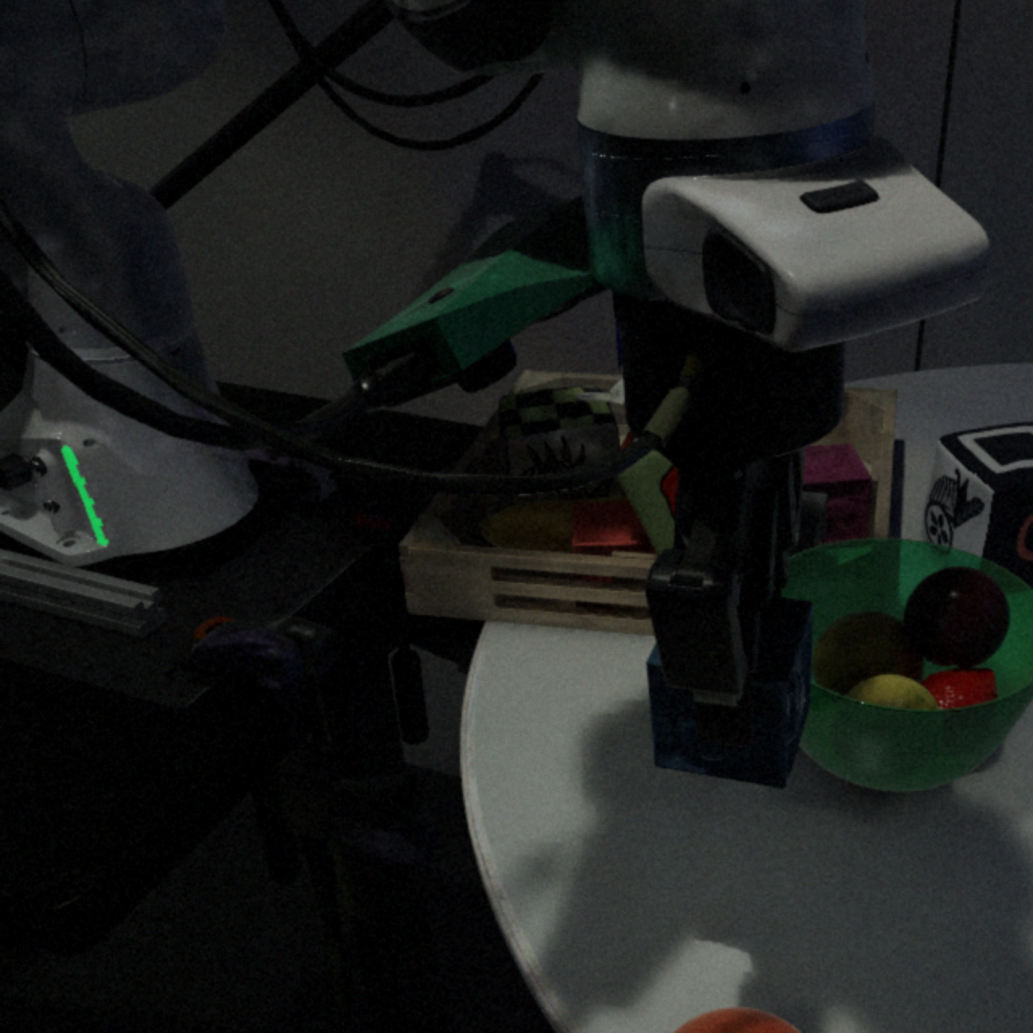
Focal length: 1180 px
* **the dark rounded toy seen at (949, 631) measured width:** 54 millimetres.
